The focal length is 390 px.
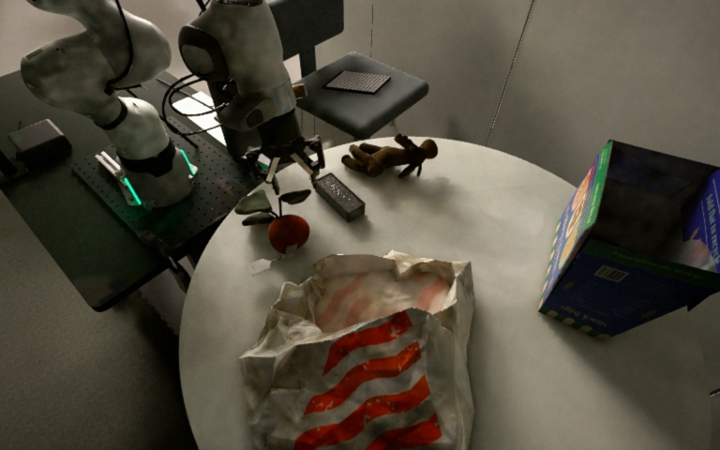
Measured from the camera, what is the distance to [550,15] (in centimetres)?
108.5

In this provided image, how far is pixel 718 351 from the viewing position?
0.957 metres

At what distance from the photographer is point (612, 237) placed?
79.5cm

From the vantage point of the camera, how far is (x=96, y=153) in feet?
3.540

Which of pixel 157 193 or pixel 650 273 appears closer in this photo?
pixel 650 273

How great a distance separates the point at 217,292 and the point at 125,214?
401 mm

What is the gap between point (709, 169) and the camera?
2.041 feet

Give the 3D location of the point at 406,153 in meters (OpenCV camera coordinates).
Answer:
(0.106, -0.163, 0.892)

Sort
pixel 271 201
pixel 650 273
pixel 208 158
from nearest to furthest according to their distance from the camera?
pixel 650 273
pixel 271 201
pixel 208 158

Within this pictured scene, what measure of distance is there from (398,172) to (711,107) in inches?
25.96

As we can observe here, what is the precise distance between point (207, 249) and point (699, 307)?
3.821 feet

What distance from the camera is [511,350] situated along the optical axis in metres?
0.655

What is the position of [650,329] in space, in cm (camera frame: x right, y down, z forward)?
(50.5, 18.2, 68.2)

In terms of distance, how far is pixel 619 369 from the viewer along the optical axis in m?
0.636

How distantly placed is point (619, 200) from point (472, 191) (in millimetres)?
282

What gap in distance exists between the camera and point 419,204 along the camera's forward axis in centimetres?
86.7
